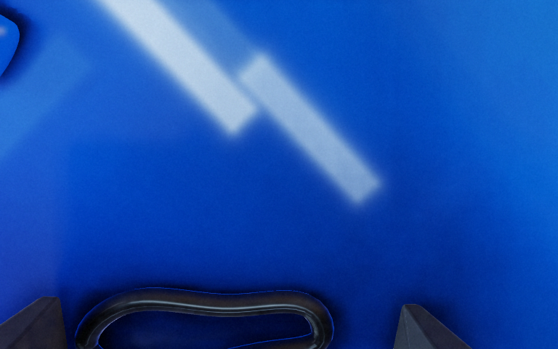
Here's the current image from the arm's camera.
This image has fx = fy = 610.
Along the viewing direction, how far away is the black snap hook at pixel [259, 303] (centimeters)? 10.6 centimetres
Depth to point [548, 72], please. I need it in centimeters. 10.2 centimetres
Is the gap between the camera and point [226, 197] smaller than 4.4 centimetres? Nope
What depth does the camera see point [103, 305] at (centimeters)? 10.6 centimetres
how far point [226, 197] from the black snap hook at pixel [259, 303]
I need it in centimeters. 1.9 centimetres
